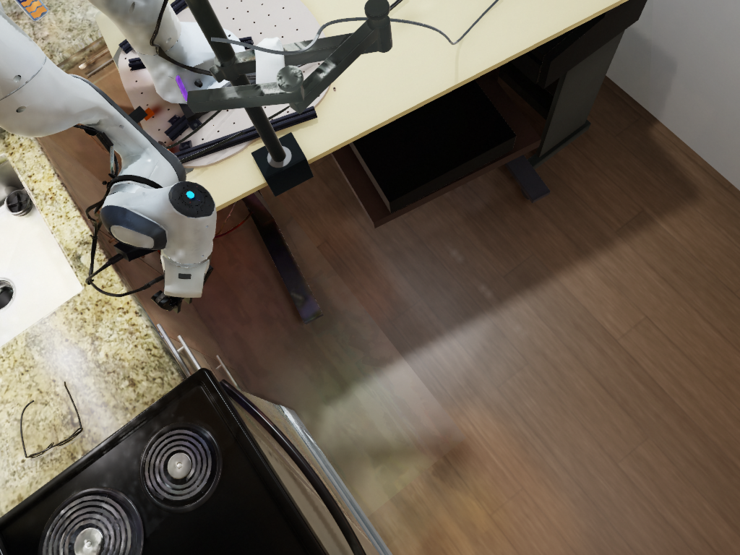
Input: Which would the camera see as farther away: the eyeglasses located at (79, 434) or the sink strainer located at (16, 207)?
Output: the sink strainer
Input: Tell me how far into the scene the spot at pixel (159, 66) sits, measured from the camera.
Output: 1.17 m
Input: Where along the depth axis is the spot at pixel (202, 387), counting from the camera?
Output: 1.25 m
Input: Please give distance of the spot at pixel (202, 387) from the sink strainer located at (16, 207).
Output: 0.95 m
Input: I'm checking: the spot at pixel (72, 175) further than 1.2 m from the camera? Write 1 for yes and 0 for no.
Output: 1
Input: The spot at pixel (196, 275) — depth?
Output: 0.98 m
